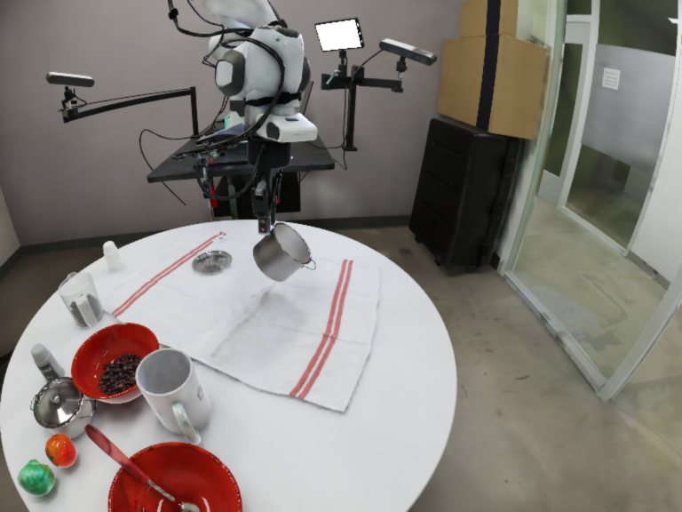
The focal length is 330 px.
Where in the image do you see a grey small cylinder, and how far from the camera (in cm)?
(43,360), 36.7 cm

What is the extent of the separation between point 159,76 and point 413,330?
2.117 meters

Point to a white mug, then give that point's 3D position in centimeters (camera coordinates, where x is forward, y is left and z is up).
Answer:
(169, 376), at (40.7, 24.9, -17.4)

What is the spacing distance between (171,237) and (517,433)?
4.728ft

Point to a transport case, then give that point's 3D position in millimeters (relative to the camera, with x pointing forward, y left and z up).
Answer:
[469, 194], at (1696, -710, 342)

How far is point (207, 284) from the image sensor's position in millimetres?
668

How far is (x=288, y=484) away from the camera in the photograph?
1.086ft

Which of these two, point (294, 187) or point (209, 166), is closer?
point (209, 166)

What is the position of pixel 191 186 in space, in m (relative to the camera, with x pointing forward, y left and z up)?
(2.095, 1.048, 0.488)

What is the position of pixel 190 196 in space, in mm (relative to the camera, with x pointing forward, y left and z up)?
(2134, 1070, 420)

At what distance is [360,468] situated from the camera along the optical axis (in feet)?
1.167

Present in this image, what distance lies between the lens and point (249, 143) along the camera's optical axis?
0.490 metres

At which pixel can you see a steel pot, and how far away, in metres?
[275,250], 0.569 metres

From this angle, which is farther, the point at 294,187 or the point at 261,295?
the point at 294,187

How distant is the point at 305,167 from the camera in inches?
37.50

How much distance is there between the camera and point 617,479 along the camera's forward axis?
0.772 m

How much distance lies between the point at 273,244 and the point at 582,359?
5.453 feet

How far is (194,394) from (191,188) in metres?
2.052

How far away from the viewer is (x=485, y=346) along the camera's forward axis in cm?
149.8

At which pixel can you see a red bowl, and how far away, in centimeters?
[117,342], 46.3 centimeters

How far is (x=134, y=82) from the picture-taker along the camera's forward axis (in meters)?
1.625

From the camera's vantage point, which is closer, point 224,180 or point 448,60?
point 224,180

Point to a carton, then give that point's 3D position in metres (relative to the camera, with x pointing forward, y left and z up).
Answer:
(486,73), at (1.442, -0.776, 0.975)
